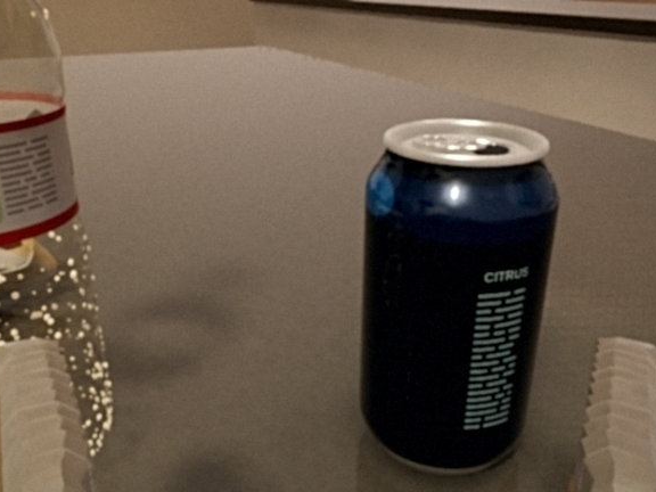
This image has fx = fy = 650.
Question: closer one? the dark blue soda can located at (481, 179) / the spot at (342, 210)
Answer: dark blue soda can located at (481, 179)

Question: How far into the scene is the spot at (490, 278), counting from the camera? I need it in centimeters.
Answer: 20.6

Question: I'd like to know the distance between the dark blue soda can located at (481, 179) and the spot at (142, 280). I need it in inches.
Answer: 10.2

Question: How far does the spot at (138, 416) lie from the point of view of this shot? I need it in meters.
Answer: 0.276

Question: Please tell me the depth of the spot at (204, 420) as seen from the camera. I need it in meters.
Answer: 0.274

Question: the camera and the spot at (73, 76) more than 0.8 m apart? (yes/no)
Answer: Yes.

